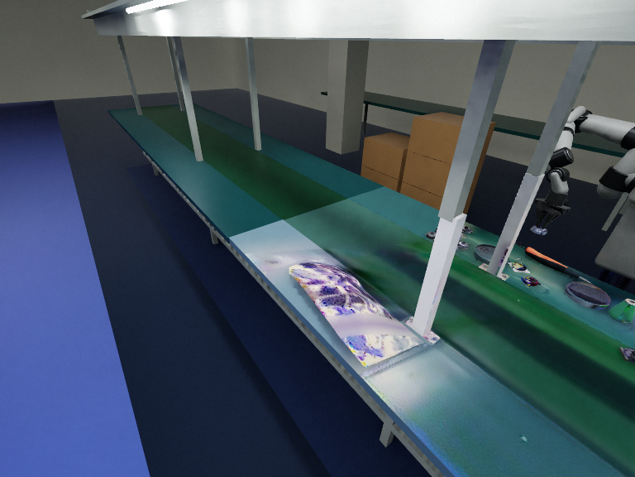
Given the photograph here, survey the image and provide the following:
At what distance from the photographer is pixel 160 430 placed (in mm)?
1425

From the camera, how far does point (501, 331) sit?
996 millimetres

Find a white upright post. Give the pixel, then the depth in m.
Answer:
(515, 218), 1.103 m

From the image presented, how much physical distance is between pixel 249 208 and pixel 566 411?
148.4 cm

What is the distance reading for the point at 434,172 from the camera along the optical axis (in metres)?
2.871

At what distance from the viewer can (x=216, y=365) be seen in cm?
171.2

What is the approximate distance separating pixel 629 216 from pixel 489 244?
0.469 meters

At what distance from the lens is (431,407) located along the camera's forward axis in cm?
78.0

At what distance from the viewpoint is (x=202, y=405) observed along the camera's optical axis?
1525 millimetres

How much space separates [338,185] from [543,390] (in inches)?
56.97

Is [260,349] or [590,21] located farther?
[260,349]

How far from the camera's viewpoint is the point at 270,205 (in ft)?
5.643

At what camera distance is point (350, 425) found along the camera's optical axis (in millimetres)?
1459

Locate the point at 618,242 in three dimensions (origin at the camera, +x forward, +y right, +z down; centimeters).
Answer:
(117.6, 114.9, 1.4)

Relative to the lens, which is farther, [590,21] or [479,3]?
[479,3]

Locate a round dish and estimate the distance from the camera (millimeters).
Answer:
(588, 294), 1135 millimeters

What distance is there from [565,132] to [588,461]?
1.070 meters

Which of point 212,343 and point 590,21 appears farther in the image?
point 212,343

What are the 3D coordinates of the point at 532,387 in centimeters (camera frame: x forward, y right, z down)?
(83.4, 58.4, 40.5)
